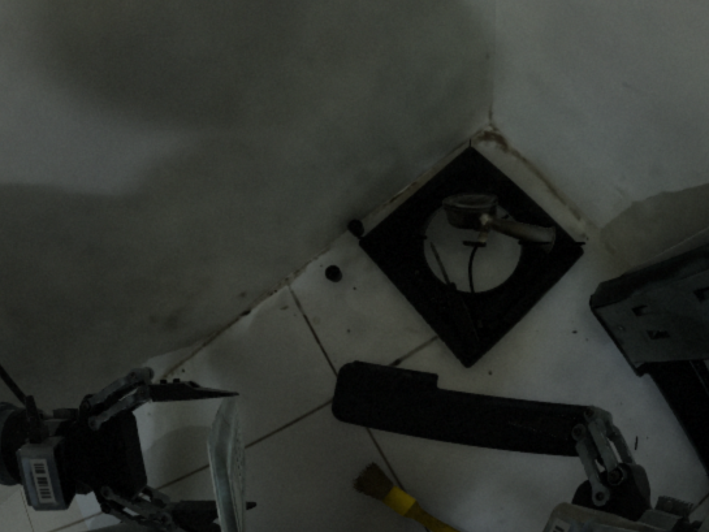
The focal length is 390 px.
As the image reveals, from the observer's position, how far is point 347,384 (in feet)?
1.523

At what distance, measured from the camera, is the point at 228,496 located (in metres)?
0.111

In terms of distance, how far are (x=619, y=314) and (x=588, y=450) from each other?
0.723 feet

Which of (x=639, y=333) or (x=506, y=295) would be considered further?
(x=506, y=295)

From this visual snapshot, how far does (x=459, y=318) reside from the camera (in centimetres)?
44.4

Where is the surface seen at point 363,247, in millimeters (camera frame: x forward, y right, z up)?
(512, 12, 24)

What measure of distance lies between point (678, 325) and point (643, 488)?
0.172m

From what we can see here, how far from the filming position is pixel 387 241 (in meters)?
0.500

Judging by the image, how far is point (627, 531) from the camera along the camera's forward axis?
3.94 inches

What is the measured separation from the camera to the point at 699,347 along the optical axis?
22.7 cm

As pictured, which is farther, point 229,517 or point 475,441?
point 475,441

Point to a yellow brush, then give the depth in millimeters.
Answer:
(375, 484), 410 millimeters

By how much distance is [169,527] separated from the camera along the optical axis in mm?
208

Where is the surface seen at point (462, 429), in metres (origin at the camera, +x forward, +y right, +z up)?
(0.414, 0.128, -0.190)

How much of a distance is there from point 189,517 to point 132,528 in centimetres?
21.6

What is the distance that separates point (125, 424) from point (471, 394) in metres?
0.364

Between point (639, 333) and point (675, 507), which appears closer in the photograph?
point (675, 507)

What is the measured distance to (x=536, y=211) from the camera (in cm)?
46.9
